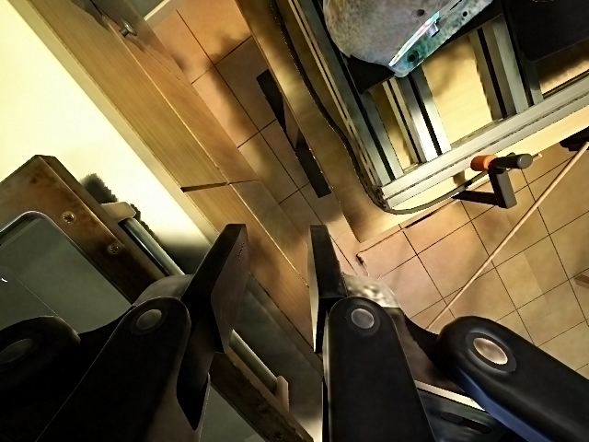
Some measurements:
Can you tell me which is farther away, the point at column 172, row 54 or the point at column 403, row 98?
the point at column 172, row 54
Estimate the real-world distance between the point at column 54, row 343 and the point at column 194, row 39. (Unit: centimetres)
around 135.1 cm
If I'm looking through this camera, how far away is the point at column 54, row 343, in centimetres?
around 3.5 cm
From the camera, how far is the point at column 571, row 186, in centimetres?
around 119.8 cm
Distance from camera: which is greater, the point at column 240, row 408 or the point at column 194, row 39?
the point at column 194, row 39
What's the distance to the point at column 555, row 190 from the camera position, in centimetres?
around 119.9 cm
